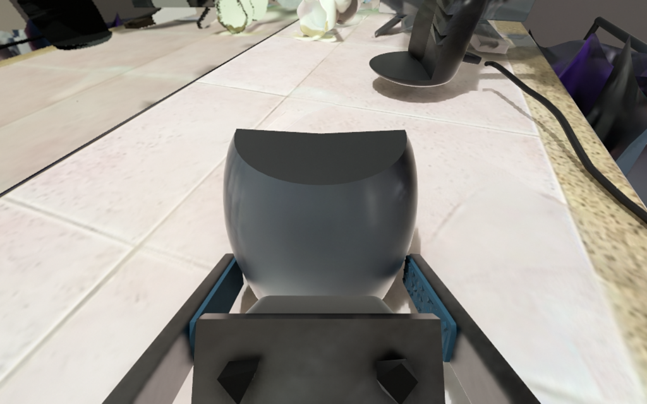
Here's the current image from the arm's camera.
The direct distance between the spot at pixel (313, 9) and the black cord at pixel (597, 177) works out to 58.3 cm.
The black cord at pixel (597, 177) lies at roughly 22.3 cm from the camera.
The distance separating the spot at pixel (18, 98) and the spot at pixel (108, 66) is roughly 9.0 cm.
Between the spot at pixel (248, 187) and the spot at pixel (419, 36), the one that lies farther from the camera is the spot at pixel (419, 36).
